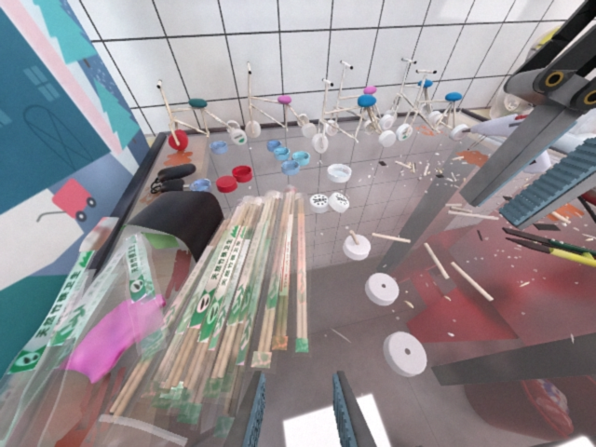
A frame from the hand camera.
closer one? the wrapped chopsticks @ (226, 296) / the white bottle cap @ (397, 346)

the white bottle cap

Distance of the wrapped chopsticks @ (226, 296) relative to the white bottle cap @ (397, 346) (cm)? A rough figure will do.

15 cm

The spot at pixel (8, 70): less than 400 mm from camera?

yes

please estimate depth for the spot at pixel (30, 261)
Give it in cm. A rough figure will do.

18 cm

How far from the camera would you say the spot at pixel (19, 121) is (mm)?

186 mm

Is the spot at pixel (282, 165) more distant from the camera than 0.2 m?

yes

